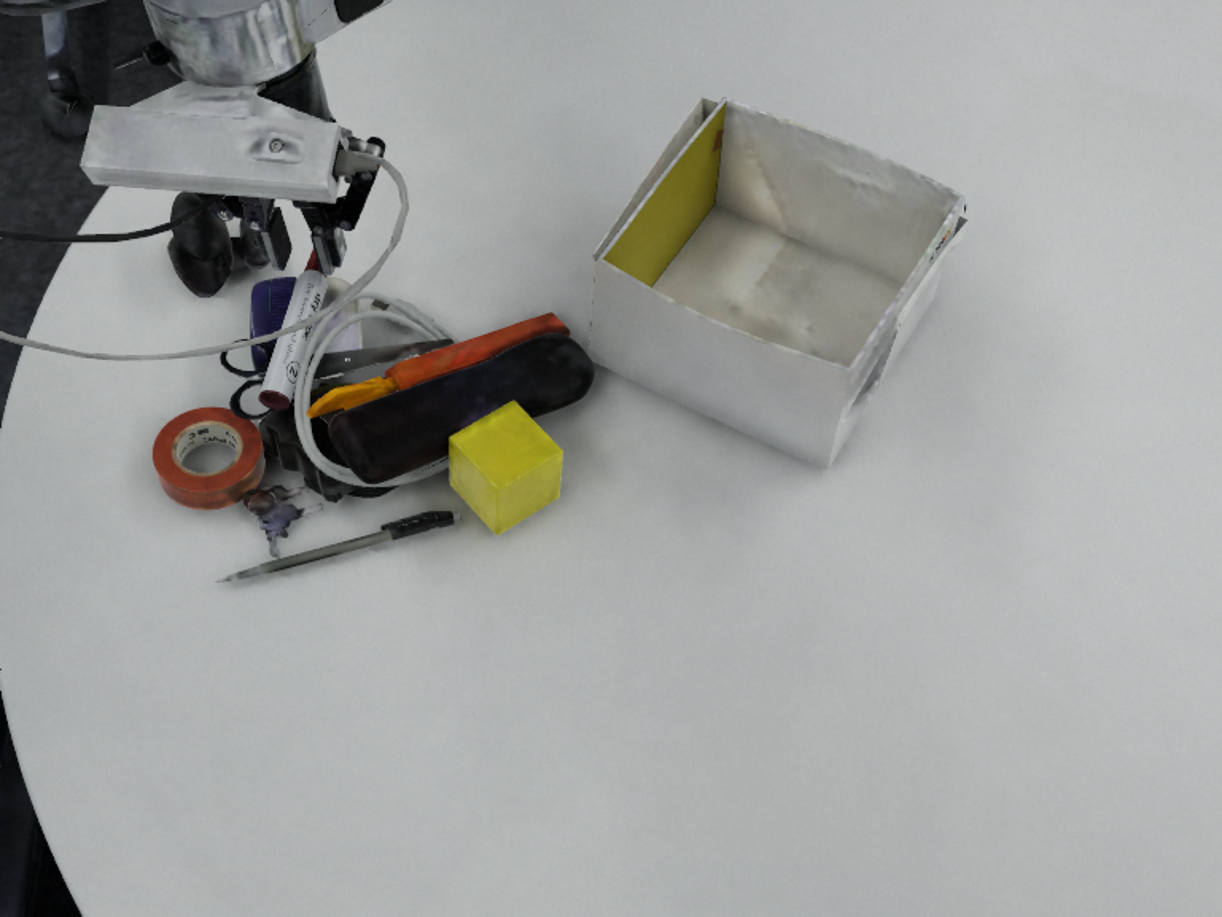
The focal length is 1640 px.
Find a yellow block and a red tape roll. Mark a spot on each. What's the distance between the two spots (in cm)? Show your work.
Yellow block: pixel (490, 451), depth: about 97.5 cm
Red tape roll: pixel (223, 422), depth: about 101.2 cm
Offset across the image: about 16.9 cm
Depth offset = 101.2 - 97.5 = 3.7 cm
Distance = sqrt(offset across the image^2 + depth offset^2) = sqrt(16.9^2 + 3.7^2) = 17.3 cm
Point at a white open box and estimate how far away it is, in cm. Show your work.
Pixel: (804, 300)
Opposite edges: (625, 205), (907, 339)
Size in the image = sqrt((907 - 625)^2 + (339 - 205)^2) = 312 px
Real size: about 20.5 cm
Distance = focal length * real size / size in the image = 1640 * 20.5 / 312 = 107.8 cm
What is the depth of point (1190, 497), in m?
1.053
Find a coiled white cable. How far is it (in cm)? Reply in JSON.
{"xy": [382, 304], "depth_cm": 109.2}
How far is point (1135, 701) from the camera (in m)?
0.959
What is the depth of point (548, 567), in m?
0.987
